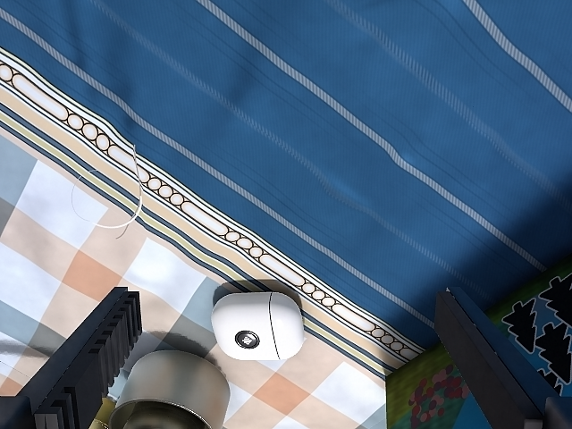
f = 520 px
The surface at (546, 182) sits 0.26 metres from the camera.
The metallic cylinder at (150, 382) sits 0.33 metres from the camera.
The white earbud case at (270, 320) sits 0.30 metres from the camera.
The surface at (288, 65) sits 0.24 metres from the camera.
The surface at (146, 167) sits 0.28 metres from the camera.
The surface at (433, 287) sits 0.30 metres from the camera.
